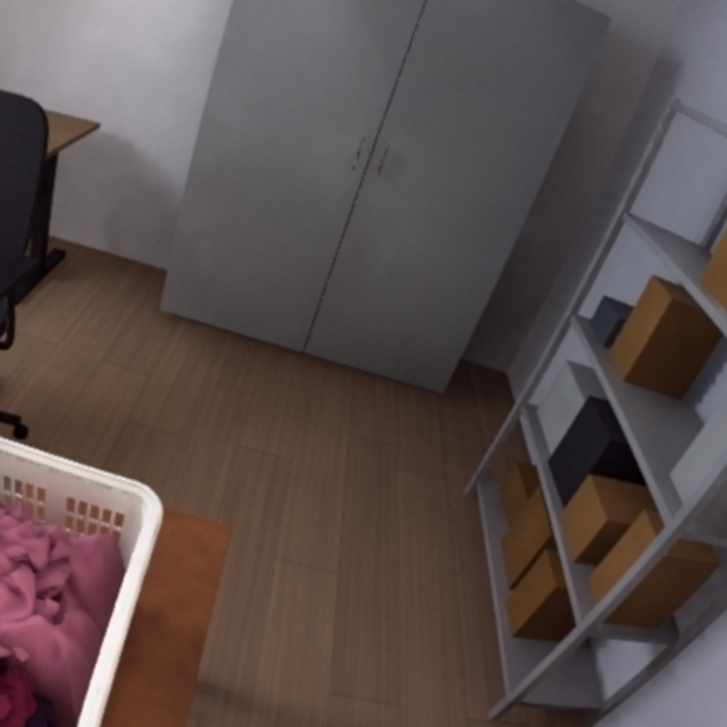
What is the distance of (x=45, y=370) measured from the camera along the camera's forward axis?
91.76 inches

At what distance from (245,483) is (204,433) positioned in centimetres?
27.7

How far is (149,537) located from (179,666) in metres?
0.279

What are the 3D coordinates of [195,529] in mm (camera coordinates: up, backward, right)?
(-330, -1219, -330)

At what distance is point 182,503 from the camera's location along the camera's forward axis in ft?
6.775

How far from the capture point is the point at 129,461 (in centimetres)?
212.6

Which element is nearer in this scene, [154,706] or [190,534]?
[154,706]

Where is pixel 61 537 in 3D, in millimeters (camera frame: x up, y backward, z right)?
(-252, -830, -429)

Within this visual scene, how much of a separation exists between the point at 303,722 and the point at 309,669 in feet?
0.578

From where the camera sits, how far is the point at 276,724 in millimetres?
1532

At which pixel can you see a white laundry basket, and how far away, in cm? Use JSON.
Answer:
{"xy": [7, 455], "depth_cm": 88.7}

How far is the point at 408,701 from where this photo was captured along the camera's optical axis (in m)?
1.718

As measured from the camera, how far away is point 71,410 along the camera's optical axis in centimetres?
221.7

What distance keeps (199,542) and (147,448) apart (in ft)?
3.647

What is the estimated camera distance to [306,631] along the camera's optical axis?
1.817 meters

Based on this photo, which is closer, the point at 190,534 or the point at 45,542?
the point at 45,542

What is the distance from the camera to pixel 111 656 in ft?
2.256
